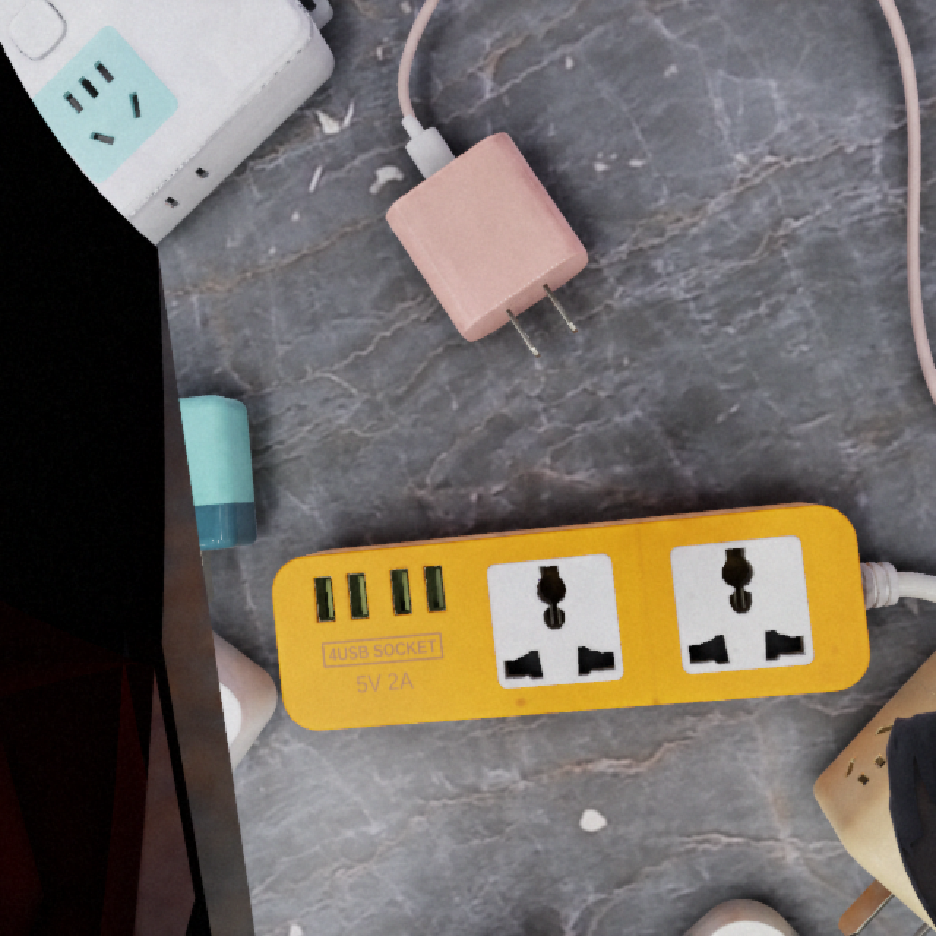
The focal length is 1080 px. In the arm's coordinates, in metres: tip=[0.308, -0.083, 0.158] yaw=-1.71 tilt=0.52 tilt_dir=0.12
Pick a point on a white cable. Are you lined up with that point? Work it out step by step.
White cable: at (916, 585)
Spot straight below the gripper: (578, 573)
Error right in the picture ≈ 0.090 m
Error up in the picture ≈ -0.004 m
Picture right, in the arm's axes = (cos(yaw), sin(yaw)) = (cos(-1.71), sin(-1.71)) = (-0.139, -0.990)
Picture up, in the arm's axes = (-sin(yaw), cos(yaw)) = (0.990, -0.139)
Move = error right × picture right + error up × picture up = 0.090 × (-0.139, -0.990) + (-0.004) × (0.990, -0.139) = (-0.016, -0.089) m
Goal = tip + move = (0.308, -0.083) + (-0.016, -0.089) = (0.292, -0.172) m
Distance to move = √((-0.016)² + (-0.089)²) = 0.090 m
Lined up (within 0.02 m)? 0.090 ≥ 0.02, so no
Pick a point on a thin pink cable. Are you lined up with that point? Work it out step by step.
Thin pink cable: at (917, 310)
Spot straight below the gripper: (578, 573)
Error right in the picture ≈ 0.094 m
Error up in the picture ≈ 0.072 m
Picture right, in the arm's axes = (cos(yaw), sin(yaw)) = (cos(-1.71), sin(-1.71)) = (-0.139, -0.990)
Picture up, in the arm's axes = (-sin(yaw), cos(yaw)) = (0.990, -0.139)
Move = error right × picture right + error up × picture up = 0.094 × (-0.139, -0.990) + 0.072 × (0.990, -0.139) = (0.058, -0.103) m
Goal = tip + move = (0.308, -0.083) + (0.058, -0.103) = (0.366, -0.186) m
Distance to move = √(0.058² + (-0.103)²) = 0.118 m
Lined up (within 0.02 m)? 0.118 ≥ 0.02, so no
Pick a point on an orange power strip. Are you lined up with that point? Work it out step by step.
Orange power strip: at (407, 609)
Spot straight below the gripper: (578, 573)
Error right in the picture ≈ -0.048 m
Error up in the picture ≈ -0.011 m
Picture right, in the arm's axes = (cos(yaw), sin(yaw)) = (cos(-1.71), sin(-1.71)) = (-0.139, -0.990)
Picture up, in the arm's axes = (-sin(yaw), cos(yaw)) = (0.990, -0.139)
Move = error right × picture right + error up × picture up = -0.048 × (-0.139, -0.990) + (-0.011) × (0.990, -0.139) = (-0.004, 0.049) m
Goal = tip + move = (0.308, -0.083) + (-0.004, 0.049) = (0.304, -0.034) m
Distance to move = √((-0.004)² + 0.049²) = 0.049 m
Lined up (within 0.02 m)? 0.049 ≥ 0.02, so no
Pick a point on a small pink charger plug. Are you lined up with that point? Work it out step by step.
Small pink charger plug: at (446, 224)
Spot straight below the gripper: (578, 573)
Error right in the picture ≈ -0.037 m
Error up in the picture ≈ 0.096 m
Picture right, in the arm's axes = (cos(yaw), sin(yaw)) = (cos(-1.71), sin(-1.71)) = (-0.139, -0.990)
Picture up, in the arm's axes = (-sin(yaw), cos(yaw)) = (0.990, -0.139)
Move = error right × picture right + error up × picture up = -0.037 × (-0.139, -0.990) + 0.096 × (0.990, -0.139) = (0.100, 0.023) m
Goal = tip + move = (0.308, -0.083) + (0.100, 0.023) = (0.408, -0.060) m
Distance to move = √(0.100² + 0.023²) = 0.103 m
Lined up (within 0.02 m)? 0.103 ≥ 0.02, so no
